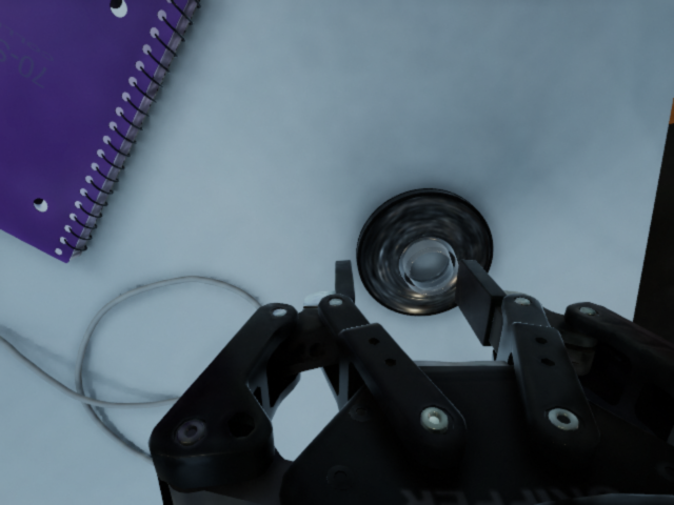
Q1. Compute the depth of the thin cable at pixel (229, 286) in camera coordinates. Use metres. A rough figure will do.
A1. 0.22 metres

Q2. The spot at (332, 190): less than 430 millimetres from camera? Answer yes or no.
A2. yes

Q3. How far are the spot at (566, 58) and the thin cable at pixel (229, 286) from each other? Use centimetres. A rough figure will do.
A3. 21 centimetres

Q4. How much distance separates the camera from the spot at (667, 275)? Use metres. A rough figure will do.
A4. 1.00 metres

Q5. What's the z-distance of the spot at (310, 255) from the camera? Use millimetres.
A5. 213 millimetres

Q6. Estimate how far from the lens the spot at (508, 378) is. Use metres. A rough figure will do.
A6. 0.09 metres

